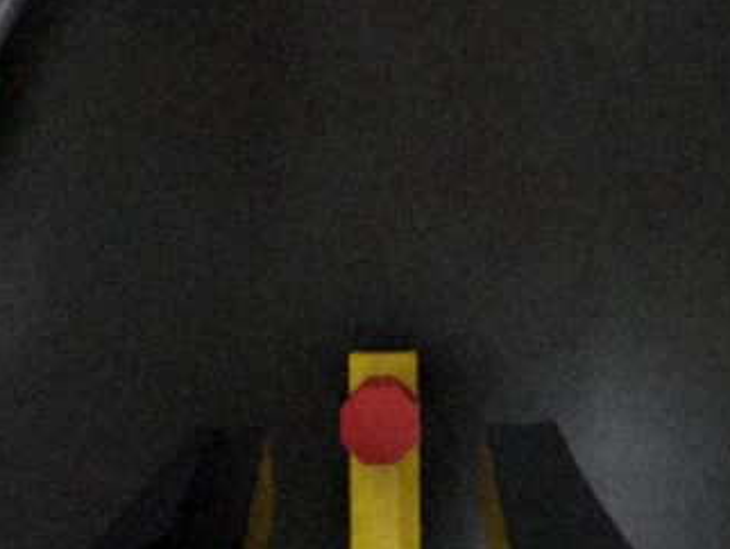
Approach-axis distance from fingertips to the yellow bar, please. [meters] Answer in JSON. -> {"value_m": 0.025}
Sideways distance, fingertips to the yellow bar (meters)? Answer in JSON. Positive means right. -> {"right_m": 0.001}
